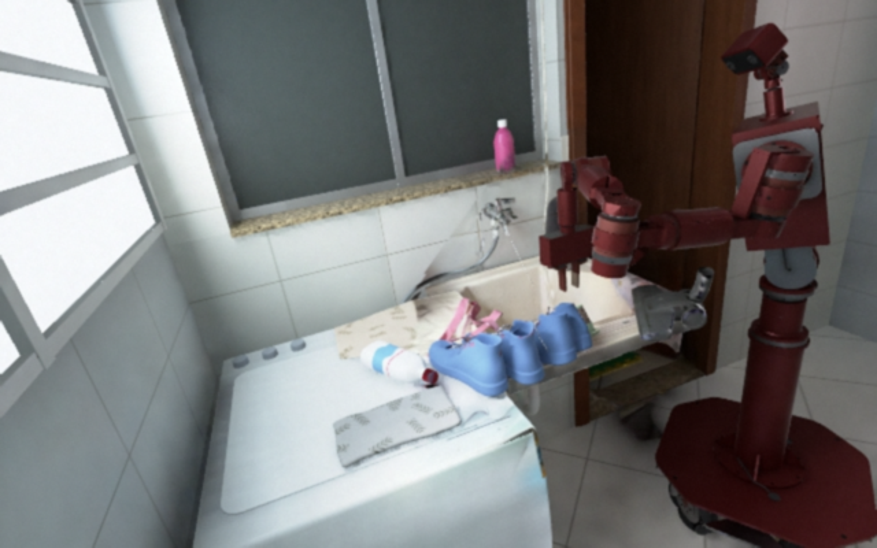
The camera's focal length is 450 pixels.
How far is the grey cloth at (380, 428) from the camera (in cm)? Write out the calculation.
Physical size ≈ 25.3 cm
Edge pixels: (335, 445), (453, 403)
Size in the image = √((453 - 335)² + (445 - 403)²) = 125 px
Distance = focal length · physical size / size in the image = 450 · 25.3 / 125 = 91.1 cm
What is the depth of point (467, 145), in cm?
160.9
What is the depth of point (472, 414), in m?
0.947
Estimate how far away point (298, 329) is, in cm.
146.7
